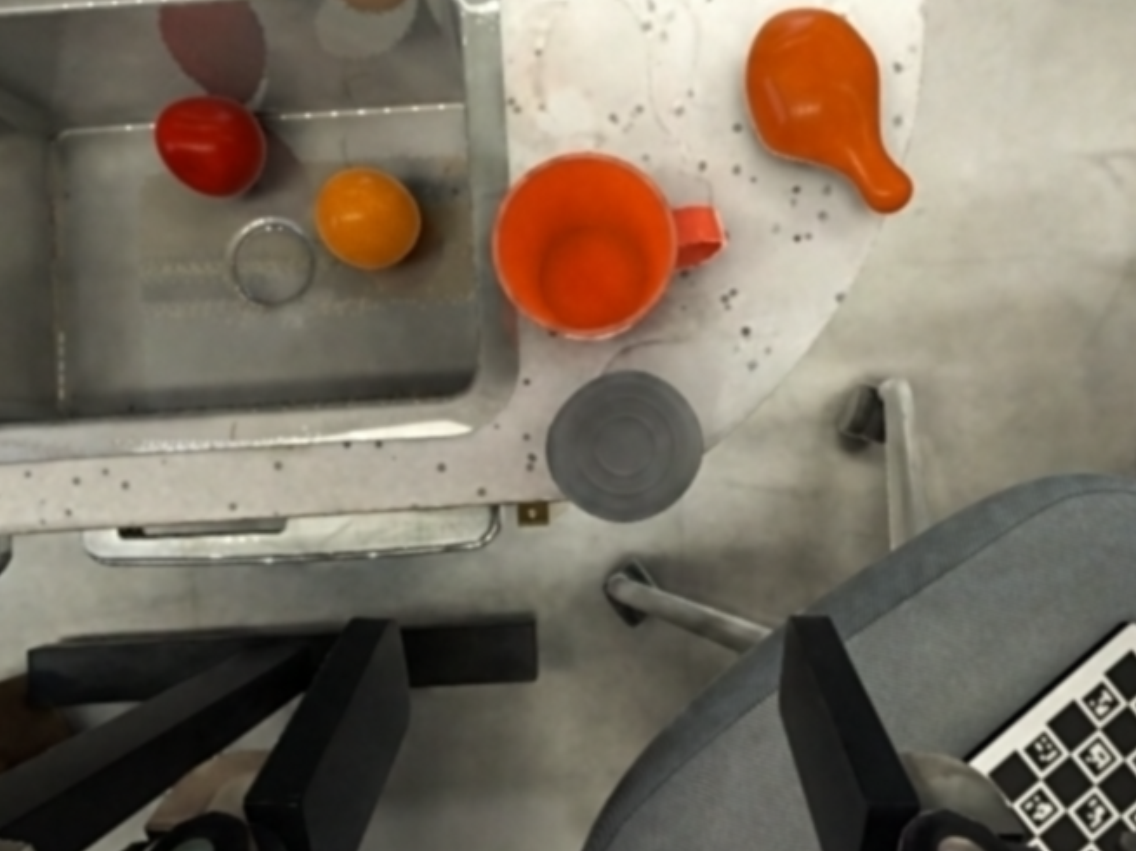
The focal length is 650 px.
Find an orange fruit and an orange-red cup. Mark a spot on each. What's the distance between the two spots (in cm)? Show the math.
Orange fruit: pixel (363, 237), depth ≈ 27.9 cm
Orange-red cup: pixel (556, 264), depth ≈ 24.2 cm
Gap across the image ≈ 8.9 cm
Depth gap = 27.9 - 24.2 = 3.7 cm
Total distance = sqrt(gap across the image^2 + depth gap^2) = sqrt(8.9^2 + 3.7^2) = 9.6 cm
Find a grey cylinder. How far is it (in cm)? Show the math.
Pixel: (624, 428)
Edges: (570, 501), (679, 392)
Size in pixels = sqrt((679 - 570)^2 + (501 - 392)^2) = 154 px
Actual size ≈ 4.3 cm
Distance from the camera = focal length * actual size / size in pixels = 650 * 4.3 / 154 = 18.1 cm
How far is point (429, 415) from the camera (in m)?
0.244
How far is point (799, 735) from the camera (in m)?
0.102
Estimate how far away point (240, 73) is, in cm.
29.0
